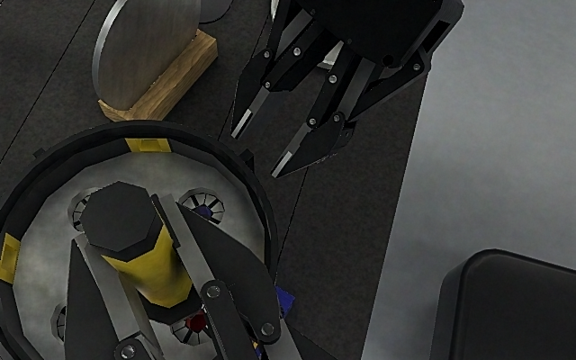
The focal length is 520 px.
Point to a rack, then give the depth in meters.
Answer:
(162, 103), 0.450 meters

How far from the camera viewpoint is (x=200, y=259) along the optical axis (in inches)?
6.00

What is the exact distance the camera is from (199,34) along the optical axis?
475mm

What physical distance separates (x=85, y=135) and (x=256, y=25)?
0.273 meters

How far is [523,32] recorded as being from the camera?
1.395 meters

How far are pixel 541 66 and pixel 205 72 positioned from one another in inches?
45.28

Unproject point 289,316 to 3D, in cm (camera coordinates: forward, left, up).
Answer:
(41.0, -0.1, -10.7)

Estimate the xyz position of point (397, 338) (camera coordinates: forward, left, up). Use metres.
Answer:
(1.071, -0.224, -0.326)

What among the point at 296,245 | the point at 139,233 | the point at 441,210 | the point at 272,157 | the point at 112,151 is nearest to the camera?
the point at 139,233

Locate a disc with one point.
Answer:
(121, 53)

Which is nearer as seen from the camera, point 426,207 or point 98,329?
point 98,329

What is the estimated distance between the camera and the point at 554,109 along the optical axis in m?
1.306

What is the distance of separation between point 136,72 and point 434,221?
0.895 m

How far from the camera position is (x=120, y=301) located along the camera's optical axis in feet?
0.481

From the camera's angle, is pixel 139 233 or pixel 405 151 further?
pixel 405 151

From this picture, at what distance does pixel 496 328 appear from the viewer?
0.878 metres

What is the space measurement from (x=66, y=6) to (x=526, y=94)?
115.2cm

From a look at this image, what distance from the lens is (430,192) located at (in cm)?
120.2

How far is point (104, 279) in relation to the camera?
0.493 ft
